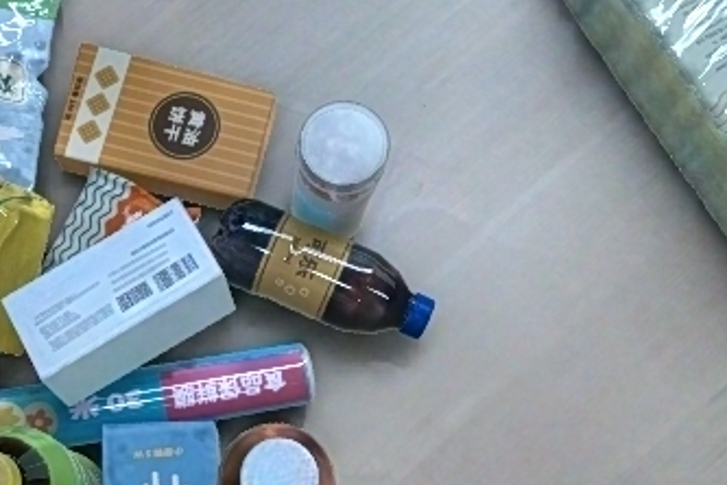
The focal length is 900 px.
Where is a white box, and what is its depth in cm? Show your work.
Pixel: (145, 276)
Edges: (28, 357), (209, 251)
Apparent size = √((209 − 28)² + (357 − 251)²) = 210 px
Real size ≈ 12.5 cm
Depth = focal length × real size ÷ apparent size = 900 × 12.5 ÷ 210 = 53.6 cm
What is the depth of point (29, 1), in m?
0.651
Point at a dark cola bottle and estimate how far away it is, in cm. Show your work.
Pixel: (352, 280)
Edges: (218, 230), (408, 312)
Apparent size = √((408 − 218)² + (312 − 230)²) = 207 px
Real size ≈ 13.7 cm
Depth = focal length × real size ÷ apparent size = 900 × 13.7 ÷ 207 = 59.6 cm
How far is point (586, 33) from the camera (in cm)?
66.2
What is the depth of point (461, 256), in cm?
64.1
